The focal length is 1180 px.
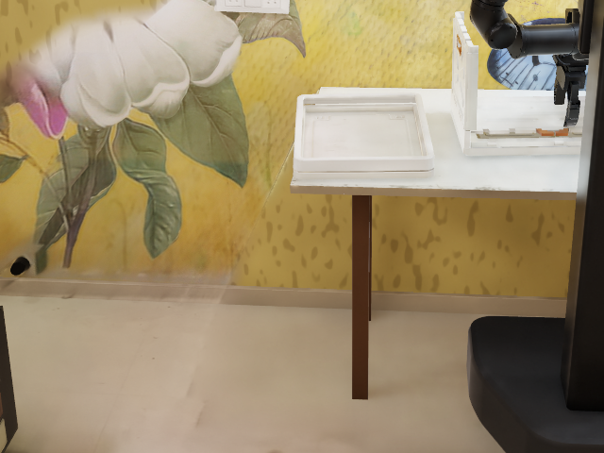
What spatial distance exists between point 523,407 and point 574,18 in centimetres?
94.2

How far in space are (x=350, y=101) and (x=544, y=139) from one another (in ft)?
1.92

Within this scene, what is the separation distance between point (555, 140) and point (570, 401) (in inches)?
26.52

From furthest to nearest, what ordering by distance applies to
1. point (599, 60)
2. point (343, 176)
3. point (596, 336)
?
point (343, 176) > point (596, 336) > point (599, 60)

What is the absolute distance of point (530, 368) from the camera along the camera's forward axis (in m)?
2.96

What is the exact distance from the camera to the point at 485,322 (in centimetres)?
317.6

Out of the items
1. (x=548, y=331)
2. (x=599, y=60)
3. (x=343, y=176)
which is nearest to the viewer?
(x=599, y=60)

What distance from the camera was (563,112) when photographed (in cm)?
318.7

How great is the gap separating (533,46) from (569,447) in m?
0.94

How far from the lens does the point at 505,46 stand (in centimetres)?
274.7

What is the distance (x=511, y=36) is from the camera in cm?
273.4

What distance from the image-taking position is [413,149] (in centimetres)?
306.4

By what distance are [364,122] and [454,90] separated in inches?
10.20

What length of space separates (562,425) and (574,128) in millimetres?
801

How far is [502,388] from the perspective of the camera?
2.89 m

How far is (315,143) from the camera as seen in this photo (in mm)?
3105

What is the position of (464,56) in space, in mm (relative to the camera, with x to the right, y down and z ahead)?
(410, -429, 2970)

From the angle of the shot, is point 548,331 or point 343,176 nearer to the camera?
point 343,176

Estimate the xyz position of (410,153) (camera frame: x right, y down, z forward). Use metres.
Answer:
(0.278, -0.188, 3.033)

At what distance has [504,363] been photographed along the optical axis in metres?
2.99

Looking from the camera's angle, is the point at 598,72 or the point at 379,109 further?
the point at 379,109

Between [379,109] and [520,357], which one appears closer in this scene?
[520,357]

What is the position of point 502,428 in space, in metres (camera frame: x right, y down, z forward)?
(0.488, 0.492, 2.870)
